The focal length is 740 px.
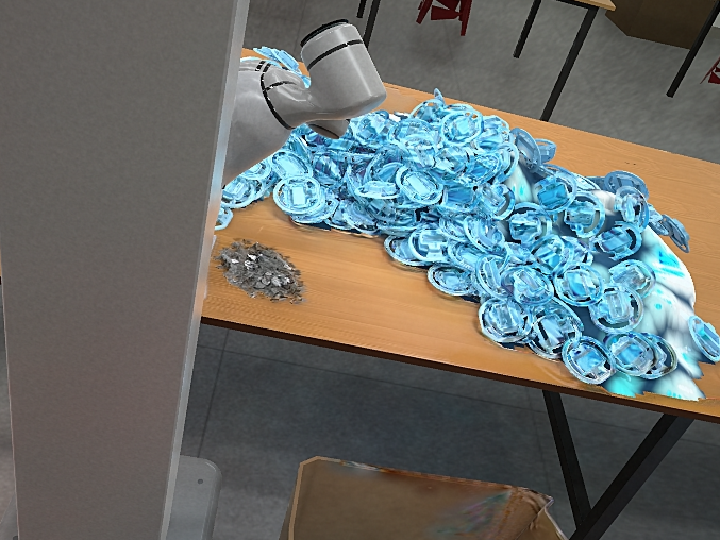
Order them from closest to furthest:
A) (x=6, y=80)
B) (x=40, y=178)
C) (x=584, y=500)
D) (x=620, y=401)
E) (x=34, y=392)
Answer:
(x=6, y=80), (x=40, y=178), (x=34, y=392), (x=620, y=401), (x=584, y=500)

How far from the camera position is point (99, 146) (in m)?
0.743

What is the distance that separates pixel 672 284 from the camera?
157.5 centimetres

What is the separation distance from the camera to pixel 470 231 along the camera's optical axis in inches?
60.02

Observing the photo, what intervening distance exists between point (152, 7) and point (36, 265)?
1.121ft

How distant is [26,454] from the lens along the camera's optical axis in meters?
1.038

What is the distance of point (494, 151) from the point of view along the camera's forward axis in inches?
63.19

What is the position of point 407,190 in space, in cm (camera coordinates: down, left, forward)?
(-16.5, -10.0, 153.9)

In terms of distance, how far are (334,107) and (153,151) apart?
0.274 m

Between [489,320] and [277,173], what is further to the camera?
[277,173]

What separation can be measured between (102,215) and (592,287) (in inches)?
39.69

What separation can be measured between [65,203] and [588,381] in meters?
0.979

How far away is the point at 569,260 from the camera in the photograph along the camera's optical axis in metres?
1.487

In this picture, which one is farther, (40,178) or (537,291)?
(537,291)

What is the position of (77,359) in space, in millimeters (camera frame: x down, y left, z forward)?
(114, 359, 925)

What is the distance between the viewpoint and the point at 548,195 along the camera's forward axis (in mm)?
1602

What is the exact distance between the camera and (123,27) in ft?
2.199
